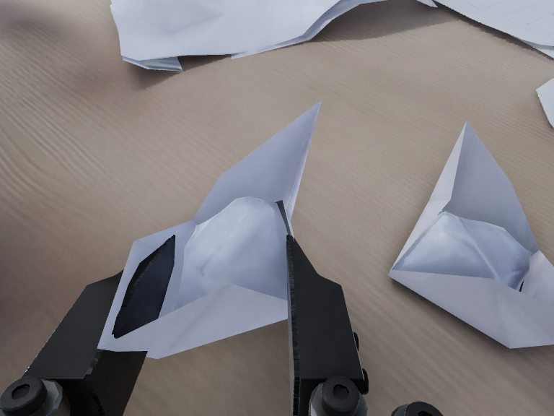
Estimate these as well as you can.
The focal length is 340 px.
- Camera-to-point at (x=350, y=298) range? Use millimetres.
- ~157mm
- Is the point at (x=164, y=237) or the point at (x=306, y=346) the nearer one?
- the point at (x=306, y=346)
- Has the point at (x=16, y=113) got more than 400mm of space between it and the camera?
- no
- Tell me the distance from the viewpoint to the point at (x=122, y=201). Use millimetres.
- ~190mm
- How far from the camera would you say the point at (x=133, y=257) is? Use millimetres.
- ~93mm
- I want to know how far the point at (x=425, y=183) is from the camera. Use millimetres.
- ~199mm
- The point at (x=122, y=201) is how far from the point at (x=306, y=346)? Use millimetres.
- ~155mm
